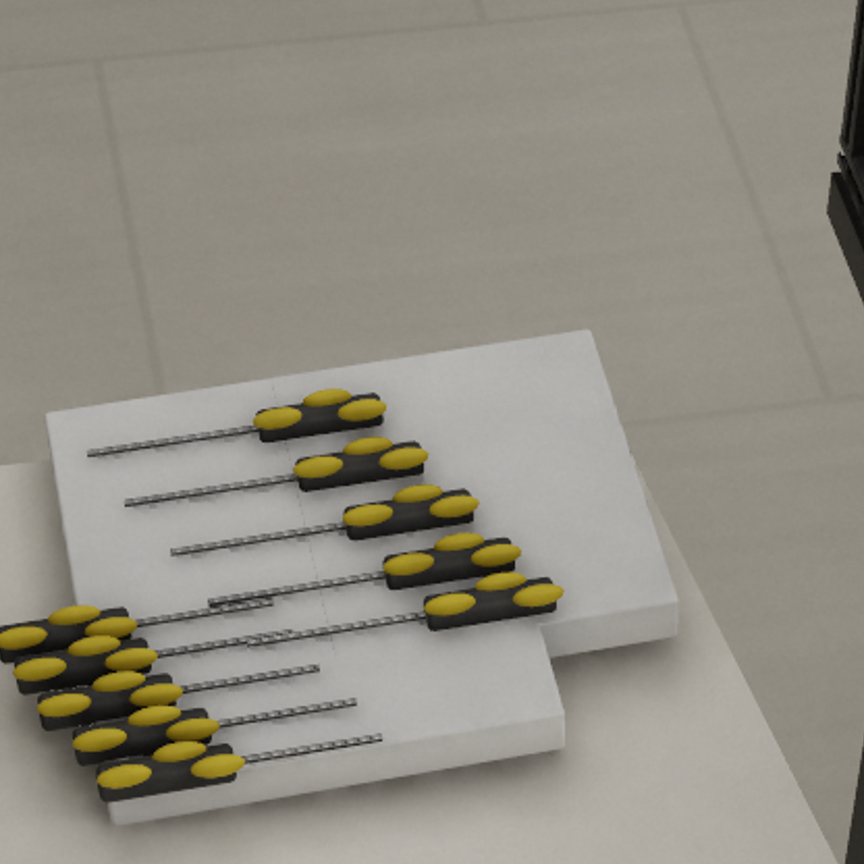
**Question:** width of the tool tray? Report lengths in meters. Format: JSON
**Answer:** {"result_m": 0.26}

**Question:** I'd like the distance from the camera to the tool tray. Report lengths in meters. Format: JSON
**Answer:** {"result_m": 1.41}

